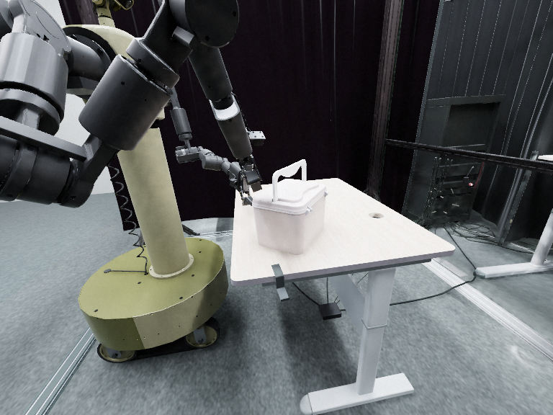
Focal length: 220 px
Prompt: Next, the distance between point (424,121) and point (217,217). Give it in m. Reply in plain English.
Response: Around 2.12 m.

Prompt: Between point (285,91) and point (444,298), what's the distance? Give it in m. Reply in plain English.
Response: Approximately 1.97 m.

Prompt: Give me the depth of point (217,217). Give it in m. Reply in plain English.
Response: The depth is 2.42 m.

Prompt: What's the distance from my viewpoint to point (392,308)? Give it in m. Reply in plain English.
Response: About 1.18 m.

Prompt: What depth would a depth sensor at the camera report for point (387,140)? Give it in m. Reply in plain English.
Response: It's roughly 1.87 m from the lens.

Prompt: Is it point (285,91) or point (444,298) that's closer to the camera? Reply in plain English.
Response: Point (444,298) is closer.

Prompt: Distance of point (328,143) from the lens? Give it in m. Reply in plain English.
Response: Depth: 2.19 m.

